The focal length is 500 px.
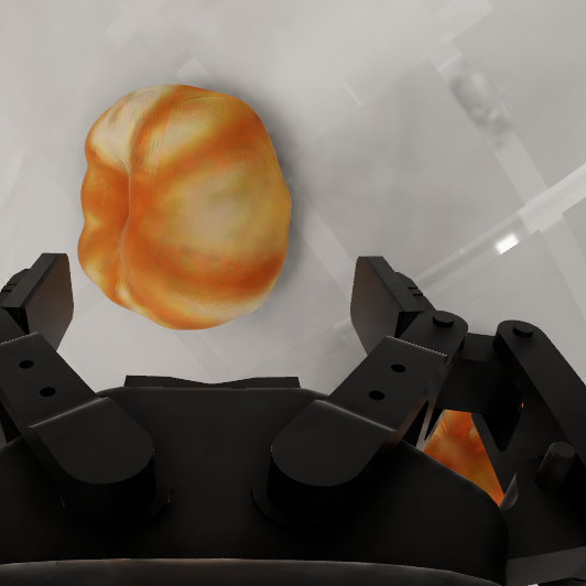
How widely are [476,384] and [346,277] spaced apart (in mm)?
128

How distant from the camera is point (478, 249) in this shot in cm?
21.2

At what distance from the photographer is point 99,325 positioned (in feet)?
0.909

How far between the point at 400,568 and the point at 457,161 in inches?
7.61

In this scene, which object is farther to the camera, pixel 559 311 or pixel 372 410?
pixel 559 311

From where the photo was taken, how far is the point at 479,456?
0.731 ft

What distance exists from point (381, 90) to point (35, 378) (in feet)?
0.571

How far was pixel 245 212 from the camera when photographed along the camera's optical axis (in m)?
0.188

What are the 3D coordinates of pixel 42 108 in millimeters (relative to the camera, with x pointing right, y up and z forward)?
(-130, 96, 228)

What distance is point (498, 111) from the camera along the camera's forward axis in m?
0.187

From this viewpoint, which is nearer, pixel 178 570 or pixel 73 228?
pixel 178 570

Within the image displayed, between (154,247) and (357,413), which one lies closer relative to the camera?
(357,413)

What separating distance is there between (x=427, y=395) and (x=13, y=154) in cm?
25.8

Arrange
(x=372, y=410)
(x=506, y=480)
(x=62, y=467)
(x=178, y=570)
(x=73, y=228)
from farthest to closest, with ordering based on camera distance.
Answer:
(x=73, y=228) → (x=506, y=480) → (x=372, y=410) → (x=62, y=467) → (x=178, y=570)

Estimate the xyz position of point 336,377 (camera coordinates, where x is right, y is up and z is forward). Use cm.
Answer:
(2.3, -4.3, 25.5)

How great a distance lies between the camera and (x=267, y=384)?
0.290 feet

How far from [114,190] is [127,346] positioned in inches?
4.07

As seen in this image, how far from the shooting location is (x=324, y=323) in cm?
24.4

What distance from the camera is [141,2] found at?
0.196m

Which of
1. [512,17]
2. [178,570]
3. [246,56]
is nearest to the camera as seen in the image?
[178,570]

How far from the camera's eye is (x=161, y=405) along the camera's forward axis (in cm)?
7.9

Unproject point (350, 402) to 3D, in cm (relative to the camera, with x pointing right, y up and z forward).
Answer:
(0.9, -1.6, 7.4)

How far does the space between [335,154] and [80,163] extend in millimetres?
131
